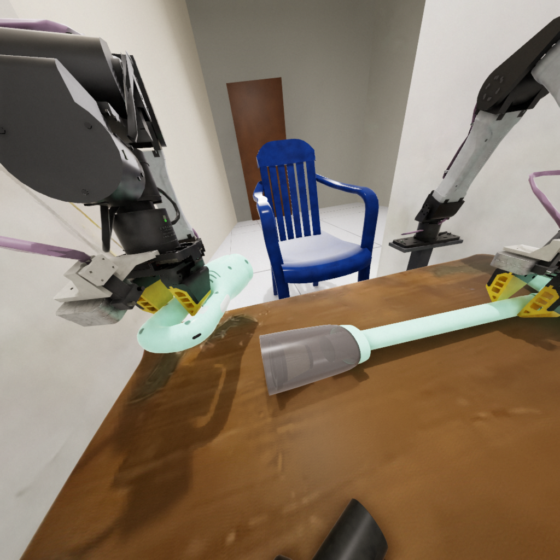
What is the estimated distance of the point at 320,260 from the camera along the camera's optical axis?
25.69 inches

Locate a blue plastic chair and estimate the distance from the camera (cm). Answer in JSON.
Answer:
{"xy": [296, 267], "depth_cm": 61.1}

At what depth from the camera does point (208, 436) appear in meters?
0.226

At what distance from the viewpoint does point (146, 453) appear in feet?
0.717

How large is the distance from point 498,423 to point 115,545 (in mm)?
417

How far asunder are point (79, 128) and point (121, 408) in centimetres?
35.4

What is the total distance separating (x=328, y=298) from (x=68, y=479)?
47.7 cm

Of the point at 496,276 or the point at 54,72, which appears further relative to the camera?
the point at 496,276

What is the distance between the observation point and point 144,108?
0.554 feet

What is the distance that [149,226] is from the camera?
18.9cm

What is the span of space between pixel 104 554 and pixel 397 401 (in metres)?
0.337

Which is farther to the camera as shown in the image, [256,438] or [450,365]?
[450,365]

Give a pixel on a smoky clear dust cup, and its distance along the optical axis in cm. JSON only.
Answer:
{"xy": [319, 354], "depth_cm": 23.4}

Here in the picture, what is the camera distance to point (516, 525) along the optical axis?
148 millimetres

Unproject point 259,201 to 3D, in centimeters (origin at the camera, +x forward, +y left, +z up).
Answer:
(65.1, 7.6, 29.2)

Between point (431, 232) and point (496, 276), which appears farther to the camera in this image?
point (431, 232)

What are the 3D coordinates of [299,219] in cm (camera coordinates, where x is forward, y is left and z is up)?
(96.1, -10.6, 33.4)

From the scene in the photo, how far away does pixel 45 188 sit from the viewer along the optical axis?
10.6 centimetres

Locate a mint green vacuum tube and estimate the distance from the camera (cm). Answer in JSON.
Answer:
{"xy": [479, 315], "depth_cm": 29.5}

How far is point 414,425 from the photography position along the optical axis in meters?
0.211
